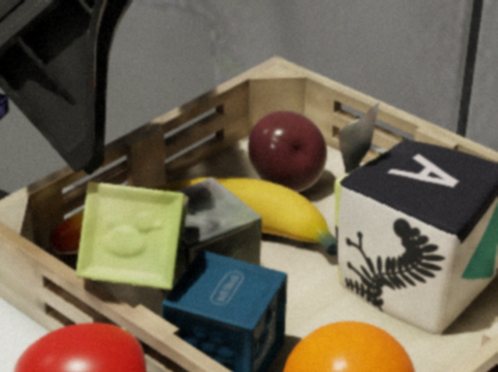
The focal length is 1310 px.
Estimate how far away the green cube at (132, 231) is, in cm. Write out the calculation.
Real size ≈ 5.3 cm
Opposite edges: (125, 284), (138, 187)
Apparent size = √((138 − 125)² + (284 − 187)²) = 98 px
Distance from the camera = focal length × real size / apparent size = 1310 × 5.3 / 98 = 70.8 cm
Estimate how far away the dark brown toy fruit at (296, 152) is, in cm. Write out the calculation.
Real size ≈ 5.4 cm
Opposite edges: (249, 136), (325, 162)
Apparent size = √((325 − 249)² + (162 − 136)²) = 80 px
Distance from the camera = focal length × real size / apparent size = 1310 × 5.4 / 80 = 88.4 cm
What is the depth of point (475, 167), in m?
0.77
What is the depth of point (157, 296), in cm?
80.7
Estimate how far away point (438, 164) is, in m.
0.78
